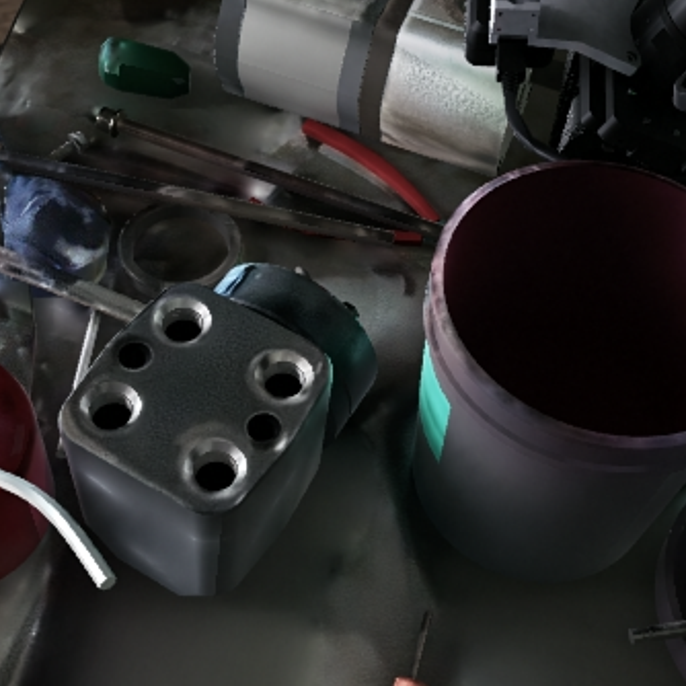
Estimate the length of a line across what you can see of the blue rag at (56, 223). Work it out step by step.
True size ≈ 5.9 cm
Opposite edges: (4, 202), (108, 244)
Apparent size = √((108 − 4)² + (244 − 202)²) = 112 px
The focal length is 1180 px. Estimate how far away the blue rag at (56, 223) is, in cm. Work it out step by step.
Distance = focal length × true size / apparent size = 1180 × 5.9 / 112 = 62.2 cm
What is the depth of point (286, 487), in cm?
47.2
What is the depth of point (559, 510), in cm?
44.9
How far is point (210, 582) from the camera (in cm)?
47.6
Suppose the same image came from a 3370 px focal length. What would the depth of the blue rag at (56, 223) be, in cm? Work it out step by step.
Distance = focal length × true size / apparent size = 3370 × 5.9 / 112 = 177.5 cm
